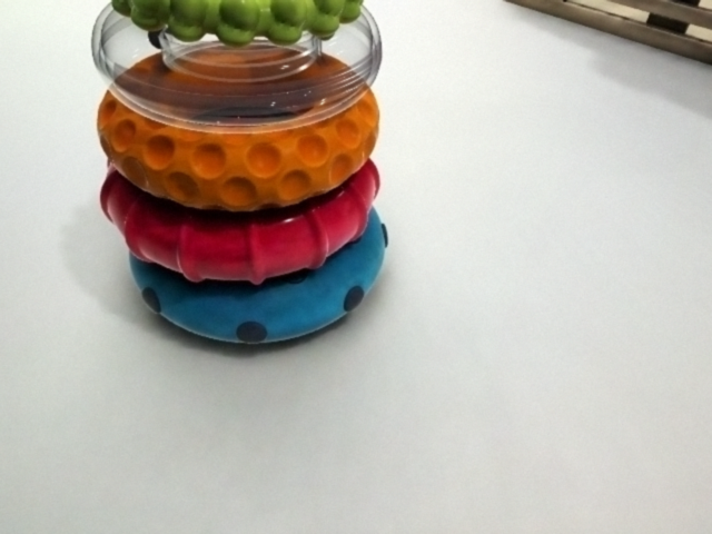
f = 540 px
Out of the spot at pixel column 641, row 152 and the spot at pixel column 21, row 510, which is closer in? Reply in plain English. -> Measured from the camera, the closer of the spot at pixel column 641, row 152 and the spot at pixel column 21, row 510 is the spot at pixel column 21, row 510.
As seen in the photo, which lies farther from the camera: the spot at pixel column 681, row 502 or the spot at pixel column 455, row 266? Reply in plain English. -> Depth comparison of the spot at pixel column 681, row 502 and the spot at pixel column 455, row 266: the farther is the spot at pixel column 455, row 266.
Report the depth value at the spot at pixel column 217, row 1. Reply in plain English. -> The z-distance from the camera to the spot at pixel column 217, row 1 is 123 mm.
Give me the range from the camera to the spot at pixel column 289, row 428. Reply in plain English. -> As far as I can tell, the spot at pixel column 289, row 428 is 167 mm from the camera.
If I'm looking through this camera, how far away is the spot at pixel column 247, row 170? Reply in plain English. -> The spot at pixel column 247, row 170 is at a depth of 141 mm.
